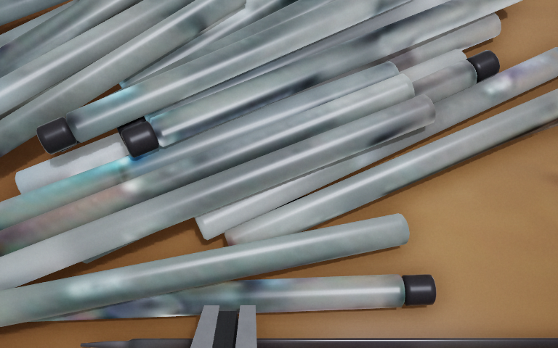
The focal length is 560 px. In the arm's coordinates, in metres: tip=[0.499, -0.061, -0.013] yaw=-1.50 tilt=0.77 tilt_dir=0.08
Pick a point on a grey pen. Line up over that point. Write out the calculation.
Grey pen: pixel (46, 251)
Where the gripper would land: (234, 335)
Gap right in the image ≈ -0.051 m
Gap up in the image ≈ 0.020 m
Image right, in the arm's axes = (cos(yaw), sin(yaw)) = (cos(-1.50), sin(-1.50)) = (0.071, -0.997)
Image up, in the arm's axes = (-sin(yaw), cos(yaw)) = (0.997, 0.071)
Move = gap right × image right + gap up × image up = -0.051 × (0.071, -0.997) + 0.020 × (0.997, 0.071) = (0.016, 0.052) m
Target = tip + move = (0.499, -0.061) + (0.016, 0.052) = (0.515, -0.009) m
Distance to move = √(0.016² + 0.052²) = 0.054 m
Already lined up (within 0.02 m)? 0.054 ≥ 0.02, so no
